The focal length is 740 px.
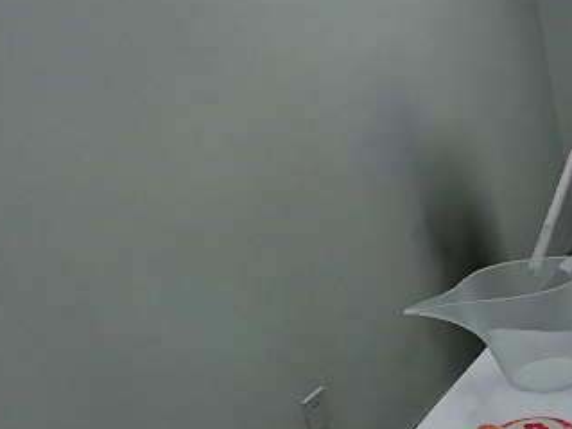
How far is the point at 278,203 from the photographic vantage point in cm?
203.6

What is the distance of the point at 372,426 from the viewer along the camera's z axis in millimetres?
2255

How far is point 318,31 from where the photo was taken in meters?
2.276

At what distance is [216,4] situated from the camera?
6.370 feet

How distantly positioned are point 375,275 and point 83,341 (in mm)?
1096

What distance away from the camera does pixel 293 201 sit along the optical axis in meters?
2.085

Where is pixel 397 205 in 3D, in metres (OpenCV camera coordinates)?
(0.381, -0.030, 2.523)

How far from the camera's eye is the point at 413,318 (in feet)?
8.279

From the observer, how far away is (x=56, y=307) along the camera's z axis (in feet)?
4.865

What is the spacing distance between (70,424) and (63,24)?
31.18 inches

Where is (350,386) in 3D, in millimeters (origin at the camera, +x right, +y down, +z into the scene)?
(193, 517, 2192)

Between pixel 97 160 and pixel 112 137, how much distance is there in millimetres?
67

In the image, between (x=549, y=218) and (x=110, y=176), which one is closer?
(x=110, y=176)

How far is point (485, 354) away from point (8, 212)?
35.56 inches

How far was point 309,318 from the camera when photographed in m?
2.078

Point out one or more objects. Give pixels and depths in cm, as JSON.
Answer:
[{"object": "clear measuring jug", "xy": [544, 302], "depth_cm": 83.5}]

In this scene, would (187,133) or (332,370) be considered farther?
(332,370)

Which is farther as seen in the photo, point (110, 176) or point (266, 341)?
point (266, 341)
